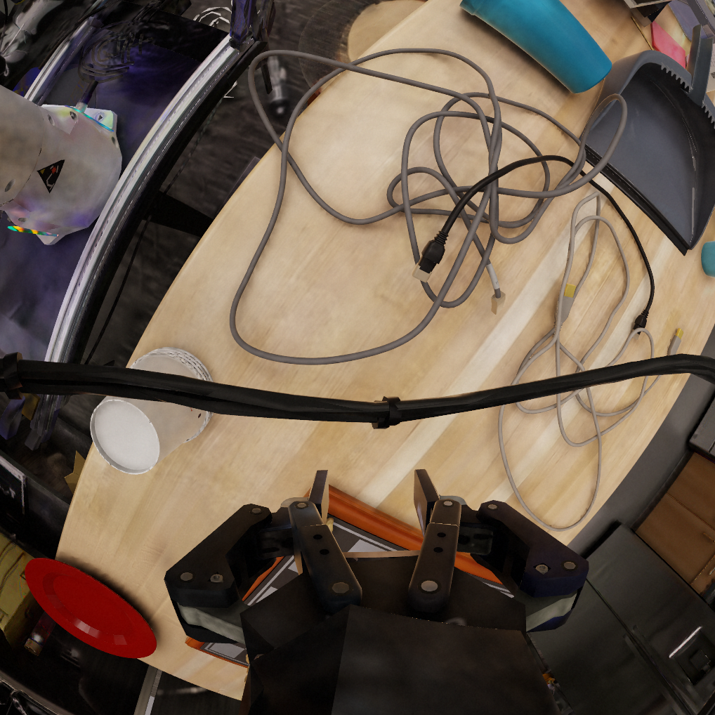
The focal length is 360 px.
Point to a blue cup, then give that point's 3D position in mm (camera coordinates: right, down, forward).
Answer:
[541,26], at (171, -306, 204)

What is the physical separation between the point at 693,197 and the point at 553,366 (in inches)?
13.70

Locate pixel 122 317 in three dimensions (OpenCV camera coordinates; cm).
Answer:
(-90.8, -15.6, 119.6)

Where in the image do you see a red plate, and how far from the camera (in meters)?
[56, 593], 0.351 meters

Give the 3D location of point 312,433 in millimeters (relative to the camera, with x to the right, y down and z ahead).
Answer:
(-41, 71, 331)

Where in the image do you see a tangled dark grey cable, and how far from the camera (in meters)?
(493,156), 0.222 meters

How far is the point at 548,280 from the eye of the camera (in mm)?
322

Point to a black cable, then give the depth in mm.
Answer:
[424, 273], 243 mm

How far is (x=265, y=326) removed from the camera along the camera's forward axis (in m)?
0.304

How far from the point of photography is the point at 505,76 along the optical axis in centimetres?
26.9

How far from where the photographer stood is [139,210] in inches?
14.50

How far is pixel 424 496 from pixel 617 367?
0.102 m

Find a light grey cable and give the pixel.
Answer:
(567, 291)

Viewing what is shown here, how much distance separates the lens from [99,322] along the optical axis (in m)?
1.187

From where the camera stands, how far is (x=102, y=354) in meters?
1.219

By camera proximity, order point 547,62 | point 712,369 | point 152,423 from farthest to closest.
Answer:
point 547,62 → point 152,423 → point 712,369

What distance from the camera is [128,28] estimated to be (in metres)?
0.292

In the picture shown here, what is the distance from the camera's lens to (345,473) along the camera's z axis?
13.57 inches

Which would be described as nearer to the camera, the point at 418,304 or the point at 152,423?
the point at 152,423

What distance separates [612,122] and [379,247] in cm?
32.6

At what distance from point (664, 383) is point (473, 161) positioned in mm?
392

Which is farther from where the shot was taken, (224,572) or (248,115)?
(248,115)
